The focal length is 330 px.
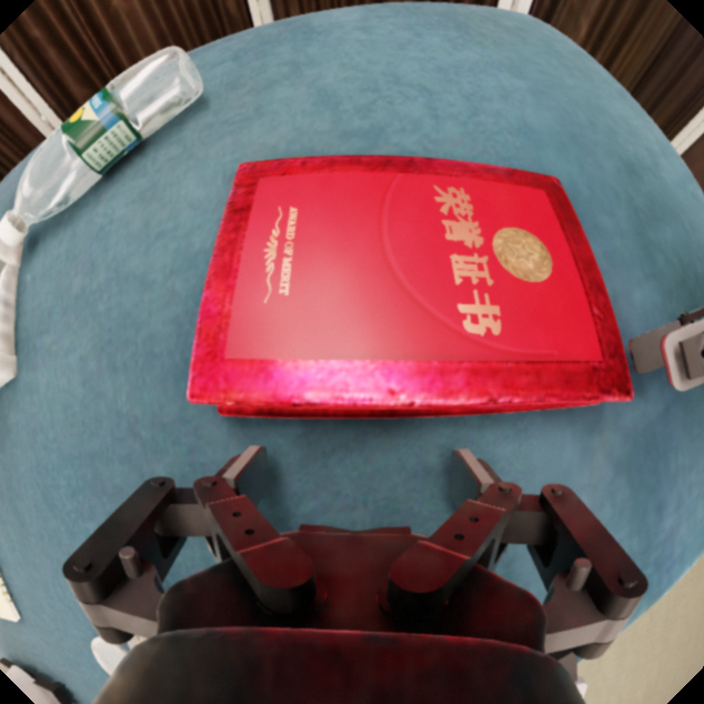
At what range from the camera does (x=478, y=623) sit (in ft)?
0.143

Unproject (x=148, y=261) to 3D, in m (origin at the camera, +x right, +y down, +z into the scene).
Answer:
(-0.134, -0.060, 0.180)

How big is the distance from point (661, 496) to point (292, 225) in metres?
0.305

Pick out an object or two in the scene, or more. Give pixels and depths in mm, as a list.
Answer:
- clear plastic bottle (50, 187): 154 mm
- certificate folder (282, 294): 143 mm

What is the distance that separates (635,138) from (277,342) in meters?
0.407

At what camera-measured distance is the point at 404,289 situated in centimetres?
14.2

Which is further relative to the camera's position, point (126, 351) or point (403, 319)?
point (126, 351)

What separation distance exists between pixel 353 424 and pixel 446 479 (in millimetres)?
56

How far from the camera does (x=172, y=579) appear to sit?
145mm

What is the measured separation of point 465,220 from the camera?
15.6 cm

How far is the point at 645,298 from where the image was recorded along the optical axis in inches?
6.58

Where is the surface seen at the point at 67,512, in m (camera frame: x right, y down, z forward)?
(-0.207, 0.117, 0.152)

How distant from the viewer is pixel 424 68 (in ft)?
0.684

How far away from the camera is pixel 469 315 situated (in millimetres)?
137

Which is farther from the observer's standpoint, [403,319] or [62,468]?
[62,468]

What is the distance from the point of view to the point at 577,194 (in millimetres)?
182

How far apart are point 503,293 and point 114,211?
27.3cm
